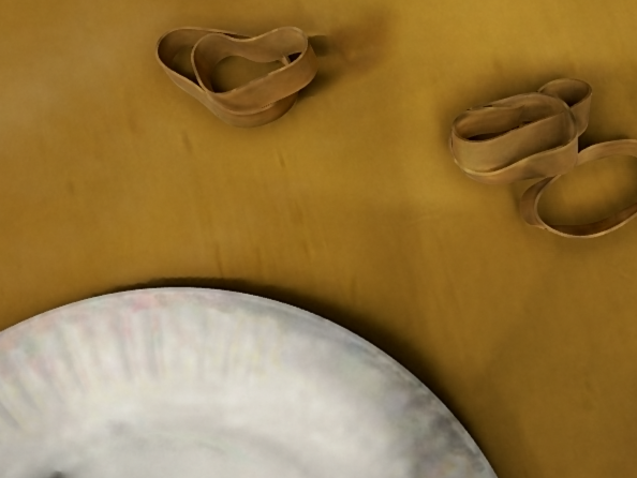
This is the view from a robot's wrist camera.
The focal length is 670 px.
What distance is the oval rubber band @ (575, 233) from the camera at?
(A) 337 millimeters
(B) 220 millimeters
(B)

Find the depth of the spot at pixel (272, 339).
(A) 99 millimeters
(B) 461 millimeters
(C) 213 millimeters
(C)

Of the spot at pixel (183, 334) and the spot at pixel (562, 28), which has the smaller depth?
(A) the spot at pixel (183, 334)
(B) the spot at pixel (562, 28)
(A)

